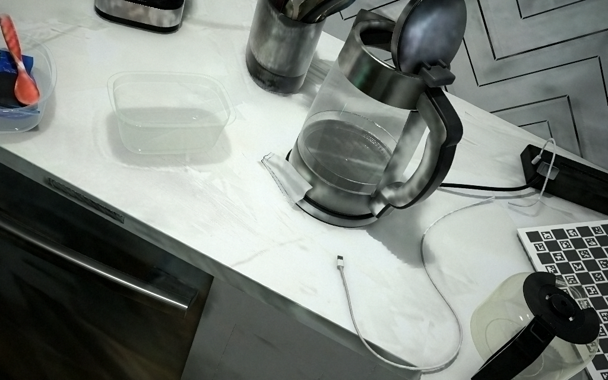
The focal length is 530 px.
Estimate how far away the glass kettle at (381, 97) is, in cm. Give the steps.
Real span ≈ 17.3 cm
Opposite edges: (327, 74), (463, 134)
Span in the image = √((463 − 327)² + (134 − 74)²) = 149 px
Distance from the camera = focal length × real span / span in the image = 530 × 17.3 / 149 = 61.5 cm
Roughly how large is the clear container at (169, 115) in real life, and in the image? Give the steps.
Real span ≈ 15.4 cm
Opposite edges: (113, 112), (235, 112)
Span in the image = 235 − 113 = 122 px
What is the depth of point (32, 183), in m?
0.69
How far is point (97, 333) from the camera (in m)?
0.88
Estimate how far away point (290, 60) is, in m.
0.83
